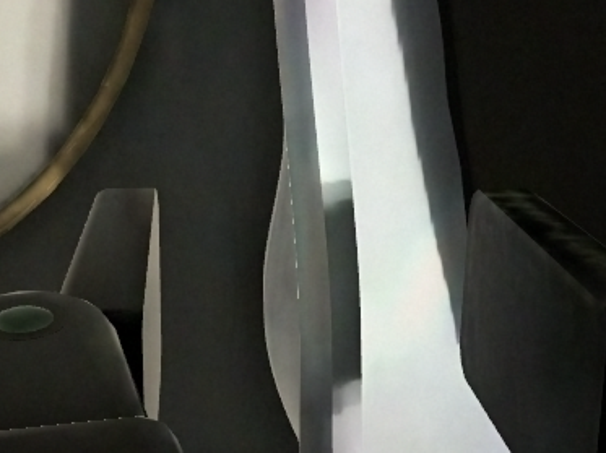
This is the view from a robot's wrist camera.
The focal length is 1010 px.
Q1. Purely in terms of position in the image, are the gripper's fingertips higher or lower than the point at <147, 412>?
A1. Higher

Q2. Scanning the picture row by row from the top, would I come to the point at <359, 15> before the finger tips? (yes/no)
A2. Yes

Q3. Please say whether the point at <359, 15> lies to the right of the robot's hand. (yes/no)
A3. Yes

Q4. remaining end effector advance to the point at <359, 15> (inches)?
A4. 2.0

